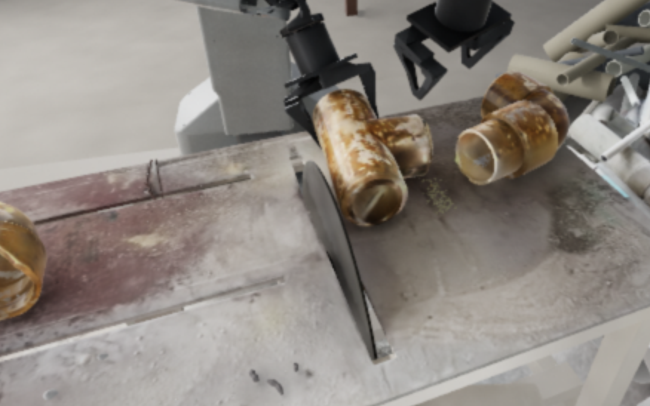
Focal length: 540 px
**How much is the distance from the stained pvc tee fitting near <385, 156> to the brown elbow fitting near <503, 150>?**
approx. 151 millimetres

**Is the brown elbow fitting near <503, 150> in front of the surface at <551, 303>, as seen from the camera? Answer yes or no.**
no

**Determine the distance from the surface at <223, 67> to the surface at <529, 225>.**
approx. 816 millimetres

